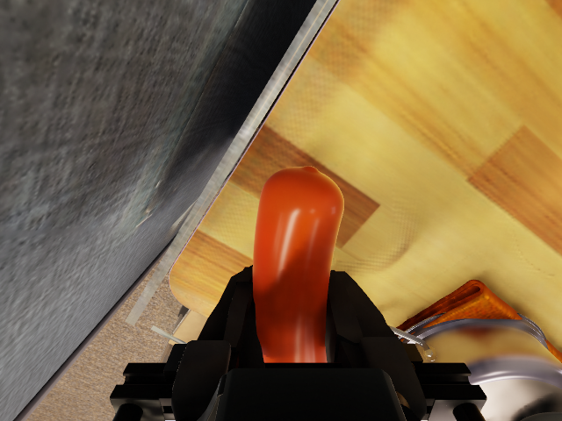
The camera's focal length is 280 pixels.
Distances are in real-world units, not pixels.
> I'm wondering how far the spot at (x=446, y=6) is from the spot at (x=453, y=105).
34 millimeters
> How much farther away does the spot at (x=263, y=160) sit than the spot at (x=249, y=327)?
32 millimeters
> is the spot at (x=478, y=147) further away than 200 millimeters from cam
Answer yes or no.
no
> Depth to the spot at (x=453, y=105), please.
111 millimeters
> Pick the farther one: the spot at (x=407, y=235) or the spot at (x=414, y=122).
the spot at (x=407, y=235)
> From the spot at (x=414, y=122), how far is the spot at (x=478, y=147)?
31 millimeters
